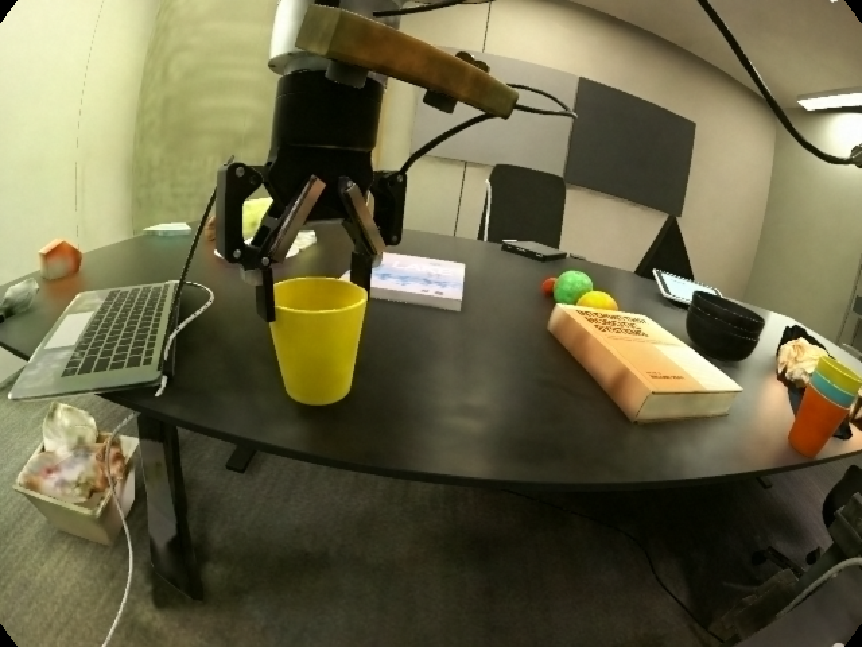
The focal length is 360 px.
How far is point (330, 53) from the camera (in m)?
0.112
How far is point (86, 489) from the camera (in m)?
0.598
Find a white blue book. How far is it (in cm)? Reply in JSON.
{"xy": [434, 287], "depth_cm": 60.2}
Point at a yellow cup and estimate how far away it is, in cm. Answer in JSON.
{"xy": [336, 312], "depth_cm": 23.2}
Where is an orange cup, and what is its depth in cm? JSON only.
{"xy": [812, 432], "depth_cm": 25.6}
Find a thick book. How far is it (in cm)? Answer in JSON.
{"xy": [683, 388], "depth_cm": 32.3}
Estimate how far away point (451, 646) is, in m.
0.613
